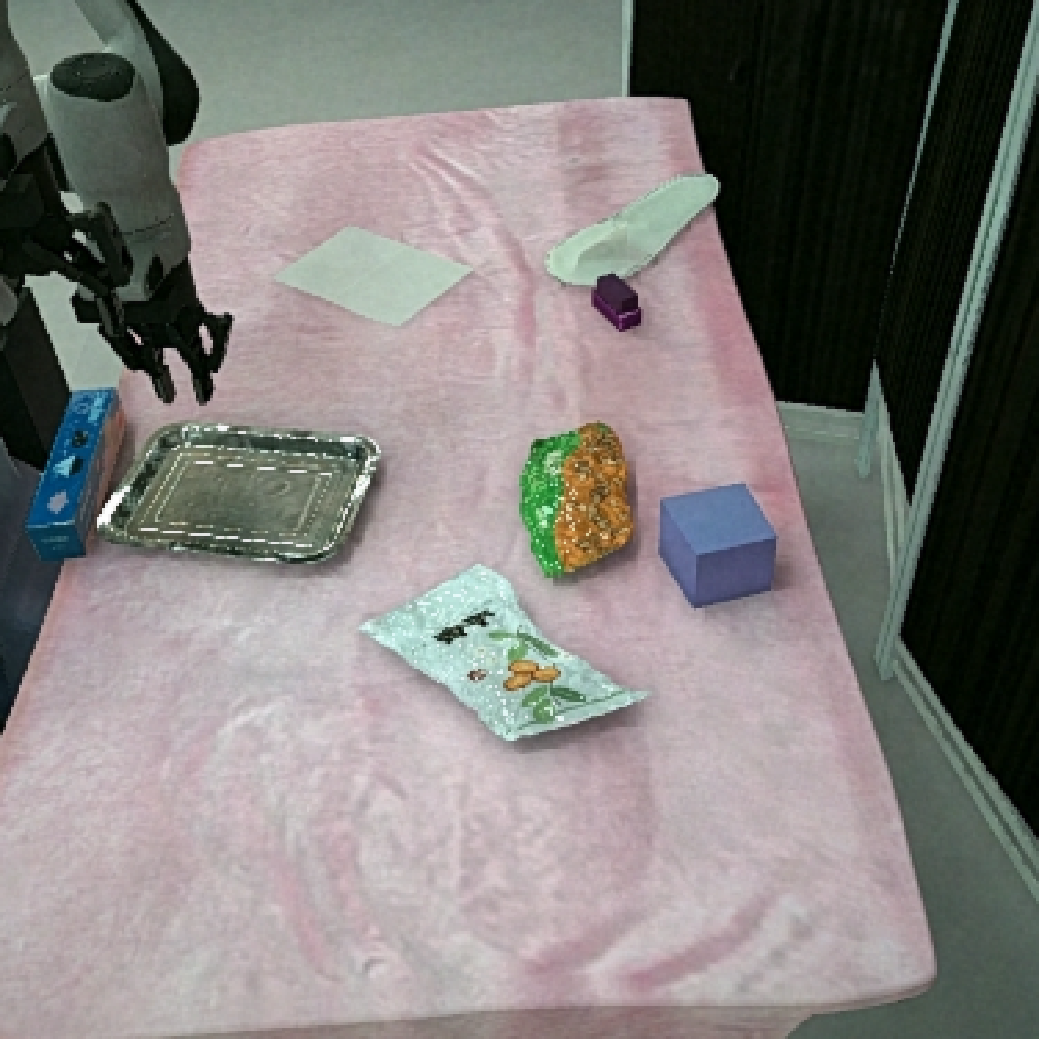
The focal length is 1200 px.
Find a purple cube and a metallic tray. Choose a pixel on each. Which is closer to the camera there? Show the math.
Purple cube: pixel (714, 562), depth ~ 103.0 cm
Metallic tray: pixel (274, 507), depth ~ 121.0 cm
Compare the depths: 103.0 < 121.0
Answer: purple cube
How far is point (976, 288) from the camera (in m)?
1.404
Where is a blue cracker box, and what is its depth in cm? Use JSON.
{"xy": [87, 446], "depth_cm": 123.2}
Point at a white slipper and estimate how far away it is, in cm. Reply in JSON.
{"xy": [617, 247], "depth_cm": 146.4}
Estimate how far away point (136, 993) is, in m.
0.854
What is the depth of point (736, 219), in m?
2.006
